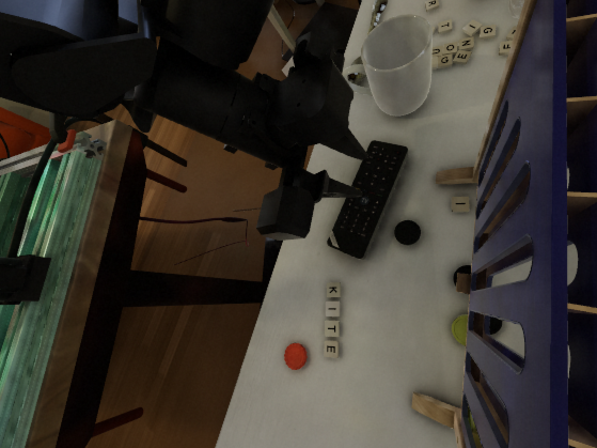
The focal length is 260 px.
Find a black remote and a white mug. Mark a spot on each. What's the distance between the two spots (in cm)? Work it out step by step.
Black remote: at (380, 160), depth ≈ 35.0 cm
White mug: at (407, 36), depth ≈ 33.5 cm
Gap in the image plane ≈ 16.0 cm
Depth gap = 35.0 − 33.5 = 1.5 cm
Distance = √(gap in the image plane² + depth gap²) = √(16.0² + 1.5²) = 16.1 cm
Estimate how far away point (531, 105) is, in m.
0.115
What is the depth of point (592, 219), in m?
0.083
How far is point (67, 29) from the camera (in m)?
0.129
